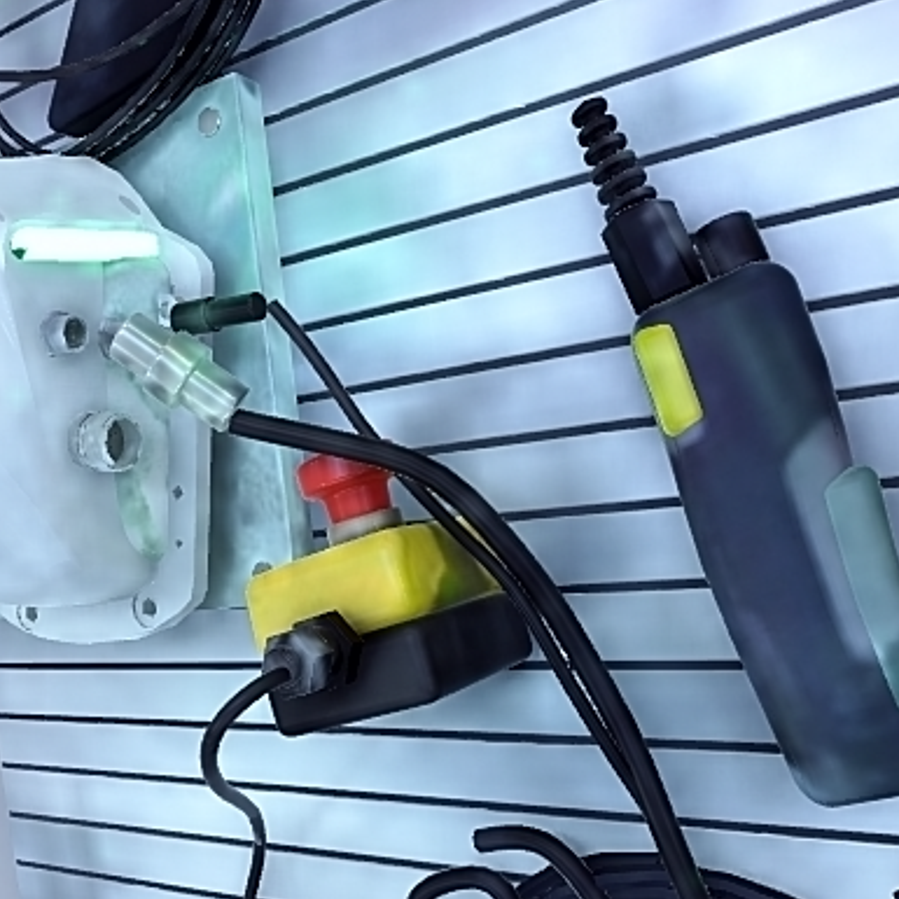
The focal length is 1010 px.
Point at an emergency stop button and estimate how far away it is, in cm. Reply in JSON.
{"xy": [386, 615], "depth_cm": 33.7}
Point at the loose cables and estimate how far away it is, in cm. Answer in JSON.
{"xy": [64, 73], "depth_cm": 40.6}
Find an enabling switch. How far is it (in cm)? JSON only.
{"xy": [813, 671], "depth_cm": 30.8}
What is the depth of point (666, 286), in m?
0.326
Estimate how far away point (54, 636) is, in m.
0.491
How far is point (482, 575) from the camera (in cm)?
37.6
